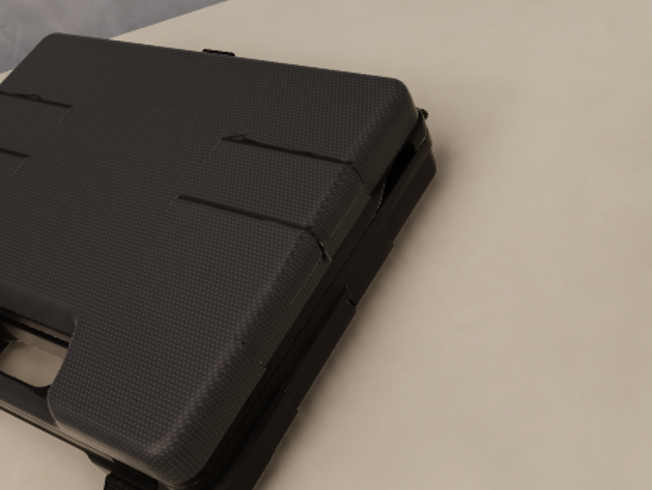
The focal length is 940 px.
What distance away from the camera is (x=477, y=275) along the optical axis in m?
0.411

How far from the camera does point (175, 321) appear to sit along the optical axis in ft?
1.224

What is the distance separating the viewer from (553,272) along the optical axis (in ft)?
1.302

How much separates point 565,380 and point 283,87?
19.0 centimetres

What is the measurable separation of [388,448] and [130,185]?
17.3 centimetres

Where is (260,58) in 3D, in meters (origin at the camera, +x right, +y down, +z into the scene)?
(-0.039, -0.114, 0.576)

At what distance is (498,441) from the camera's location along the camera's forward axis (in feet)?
1.168

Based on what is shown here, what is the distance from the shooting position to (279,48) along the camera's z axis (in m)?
0.576

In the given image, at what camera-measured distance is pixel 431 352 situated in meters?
0.394

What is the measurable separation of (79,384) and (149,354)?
0.101ft

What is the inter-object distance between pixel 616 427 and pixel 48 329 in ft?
0.816

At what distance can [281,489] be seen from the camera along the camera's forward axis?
1.240 ft

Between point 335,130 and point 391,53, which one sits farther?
point 391,53

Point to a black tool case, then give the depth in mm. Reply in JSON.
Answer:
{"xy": [108, 174], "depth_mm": 451}

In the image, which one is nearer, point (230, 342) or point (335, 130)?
point (230, 342)

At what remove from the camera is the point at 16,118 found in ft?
1.683

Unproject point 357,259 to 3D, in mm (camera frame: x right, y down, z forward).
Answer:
(14, 6, 409)

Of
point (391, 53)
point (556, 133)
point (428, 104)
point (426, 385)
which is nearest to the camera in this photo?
point (426, 385)
